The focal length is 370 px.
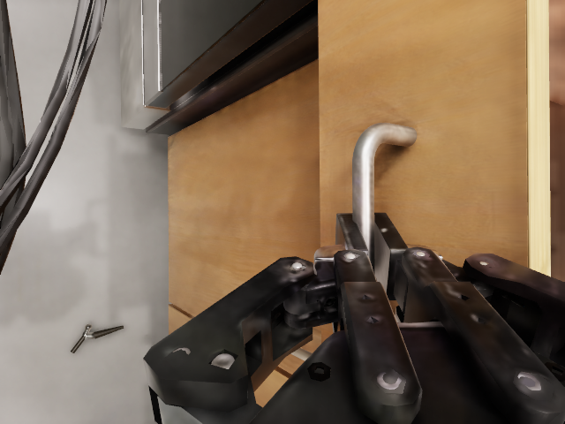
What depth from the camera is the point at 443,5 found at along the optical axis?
16.0 cm

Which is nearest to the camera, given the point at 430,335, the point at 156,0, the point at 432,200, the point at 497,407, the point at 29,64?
the point at 497,407

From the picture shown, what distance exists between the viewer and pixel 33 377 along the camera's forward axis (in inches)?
28.86

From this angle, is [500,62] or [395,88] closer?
[500,62]

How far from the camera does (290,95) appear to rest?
42.1 centimetres

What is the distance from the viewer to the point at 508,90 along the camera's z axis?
140mm

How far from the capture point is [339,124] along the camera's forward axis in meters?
0.213

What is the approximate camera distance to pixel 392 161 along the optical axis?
18.3 cm

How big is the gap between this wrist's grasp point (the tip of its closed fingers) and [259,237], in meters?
0.314

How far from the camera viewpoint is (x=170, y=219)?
0.759m

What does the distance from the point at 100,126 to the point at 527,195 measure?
2.761 ft

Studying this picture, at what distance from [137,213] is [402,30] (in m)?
0.777

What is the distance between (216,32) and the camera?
384 mm

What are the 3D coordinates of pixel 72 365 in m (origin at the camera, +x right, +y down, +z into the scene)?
(-0.433, 0.316, 0.772)

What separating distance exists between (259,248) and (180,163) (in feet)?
1.045

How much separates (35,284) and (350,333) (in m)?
0.831

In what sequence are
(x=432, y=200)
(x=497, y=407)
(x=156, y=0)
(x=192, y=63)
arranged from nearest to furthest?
(x=497, y=407) < (x=432, y=200) < (x=192, y=63) < (x=156, y=0)

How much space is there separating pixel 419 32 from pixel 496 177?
0.076 m

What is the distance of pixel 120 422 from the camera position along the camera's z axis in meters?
0.824

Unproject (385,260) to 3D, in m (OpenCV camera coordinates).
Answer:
(0.038, 0.018, 0.139)

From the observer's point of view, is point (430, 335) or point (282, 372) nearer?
point (430, 335)

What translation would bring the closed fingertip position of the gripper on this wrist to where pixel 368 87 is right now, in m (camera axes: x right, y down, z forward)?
(0.010, -0.075, 0.025)

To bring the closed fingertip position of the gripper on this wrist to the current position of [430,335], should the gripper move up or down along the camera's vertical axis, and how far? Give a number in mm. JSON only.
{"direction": "down", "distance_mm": 19}

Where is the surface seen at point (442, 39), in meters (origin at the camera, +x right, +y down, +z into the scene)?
(0.069, -0.074, 0.161)

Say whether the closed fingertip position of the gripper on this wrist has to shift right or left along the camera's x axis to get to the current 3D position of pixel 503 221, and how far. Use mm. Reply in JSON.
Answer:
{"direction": "right", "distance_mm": 49}

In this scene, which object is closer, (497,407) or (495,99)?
(497,407)

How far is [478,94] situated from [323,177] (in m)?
0.096
